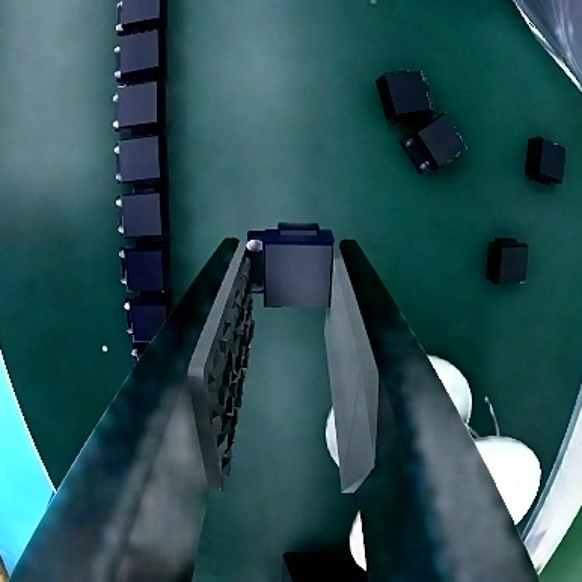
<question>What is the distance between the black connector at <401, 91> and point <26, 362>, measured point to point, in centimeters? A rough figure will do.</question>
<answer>roughly 19 centimeters</answer>
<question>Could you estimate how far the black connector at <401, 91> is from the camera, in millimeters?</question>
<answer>roughly 114 millimeters</answer>
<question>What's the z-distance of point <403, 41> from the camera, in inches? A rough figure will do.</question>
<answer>roughly 5 inches</answer>
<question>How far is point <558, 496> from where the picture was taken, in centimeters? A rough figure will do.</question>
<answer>roughly 19 centimeters</answer>
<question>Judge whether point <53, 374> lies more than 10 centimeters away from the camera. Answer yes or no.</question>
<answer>yes</answer>
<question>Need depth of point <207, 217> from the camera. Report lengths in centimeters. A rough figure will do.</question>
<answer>roughly 13 centimeters</answer>
